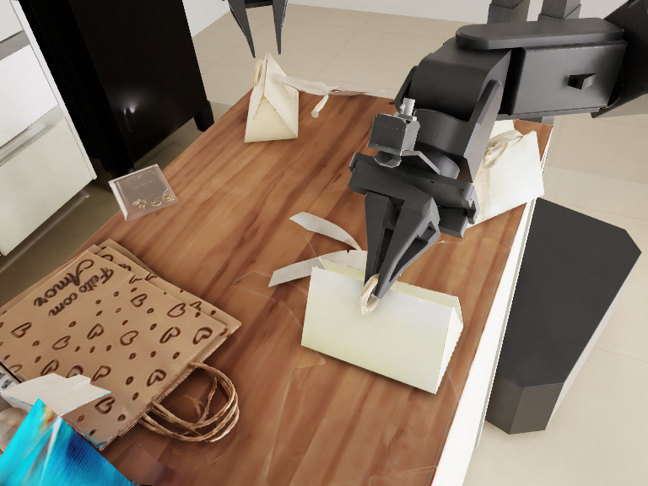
(1) Okay, pixel (342, 116) versus the cream gift box at pixel (365, 326): which one's closer to the camera?
Solution: Looks like the cream gift box at pixel (365, 326).
(2) Camera distance of the white ribbon at pixel (321, 85)?
Solution: Close to 0.801 m.
(3) How far off is the clear pouch at pixel (154, 195) from whoever took this picture?
Solution: Maybe 0.675 m.
(4) At what distance from the camera does pixel (534, 259) appear?
Solution: About 1.424 m.
(5) Report the point-to-point distance between the white ribbon at pixel (321, 85) and the clear pouch at pixel (154, 195).
Solution: It comes to 0.296 m.
(6) For this photo, is the brown paper bag at pixel (213, 310) or pixel (110, 169) closer to the camera?
Solution: The brown paper bag at pixel (213, 310) sits closer.
(7) Please report the distance between the lens and pixel (424, 89).
Solution: 0.446 m, roughly.
